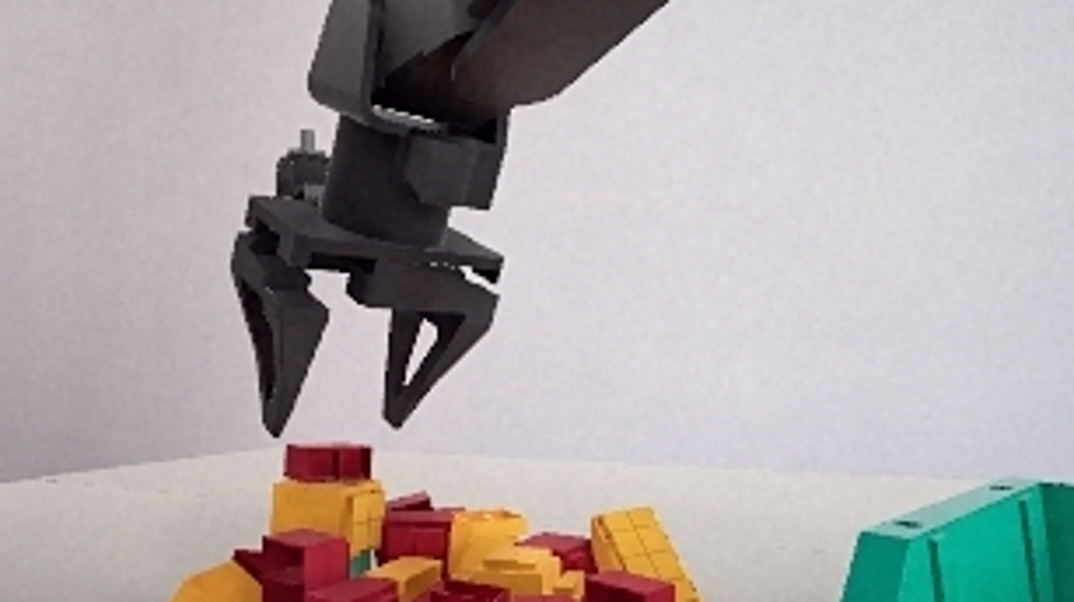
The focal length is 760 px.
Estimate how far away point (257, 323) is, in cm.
33.8
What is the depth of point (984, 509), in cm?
22.8
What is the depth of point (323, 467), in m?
0.355
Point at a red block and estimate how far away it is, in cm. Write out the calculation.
Pixel: (330, 460)
Endpoints: (283, 462), (370, 462)
Size in the image = 370 − 283 = 87 px
Real size ≈ 4.0 cm
Distance from the camera = focal length × real size / size in the image = 760 × 4.0 / 87 = 34.9 cm
